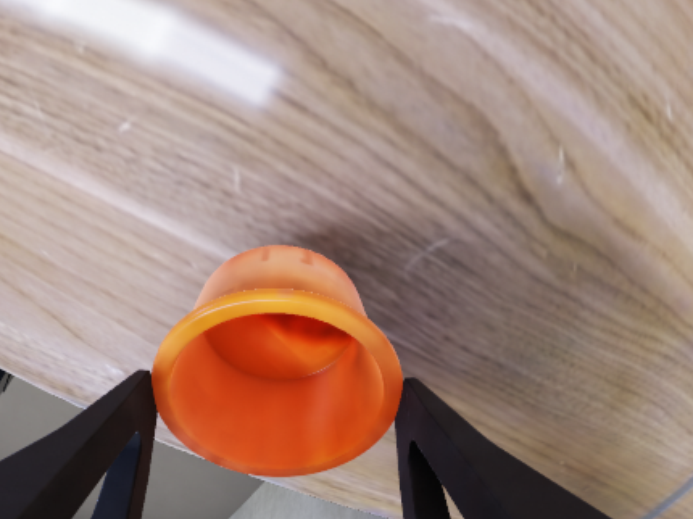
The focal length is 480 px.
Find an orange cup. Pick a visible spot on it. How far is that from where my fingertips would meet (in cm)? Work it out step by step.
Where the fingertips would meet: at (276, 395), depth ≈ 11.1 cm
Orange cup: at (323, 387), depth ≈ 14.3 cm
Ahead = object depth - fingertip depth = 14.3 - 11.1 = 3.2 cm
Right of the fingertips ≈ 1.4 cm
Down from the fingertips ≈ 0.4 cm
Total distance = √(ahead² + right² + down²) = √(3.2² + 1.4² + 0.4²) = 3.5 cm
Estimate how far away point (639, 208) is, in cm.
14.8
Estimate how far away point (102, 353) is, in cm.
19.4
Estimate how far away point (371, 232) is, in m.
0.160
